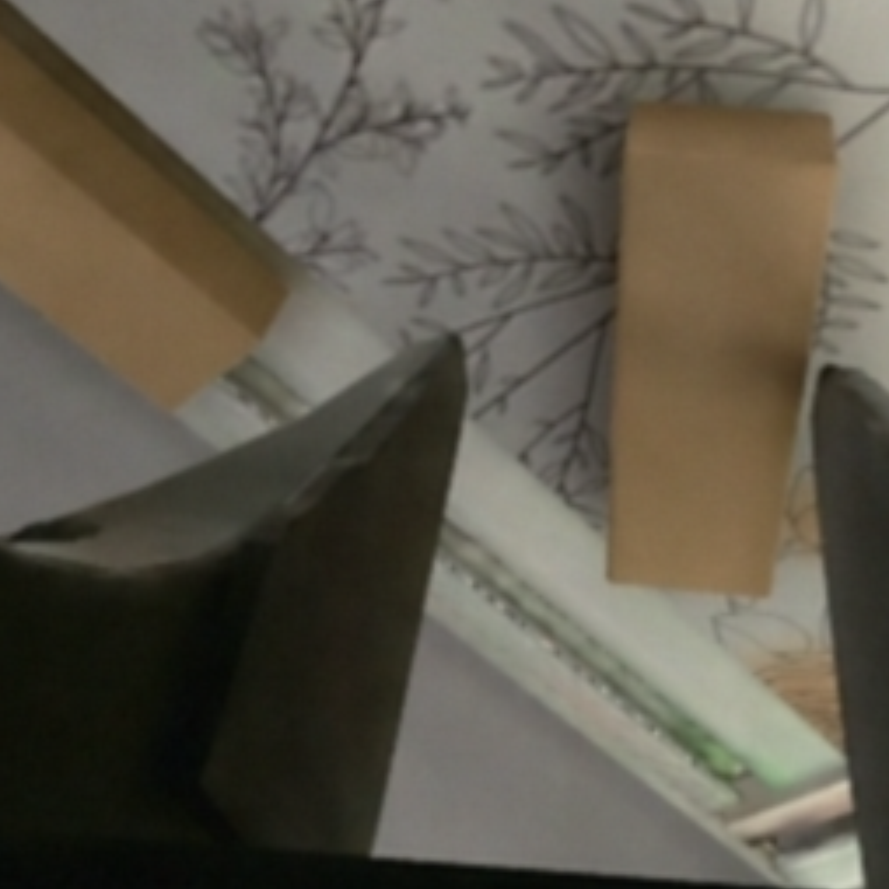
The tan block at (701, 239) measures 1.0 inches across.
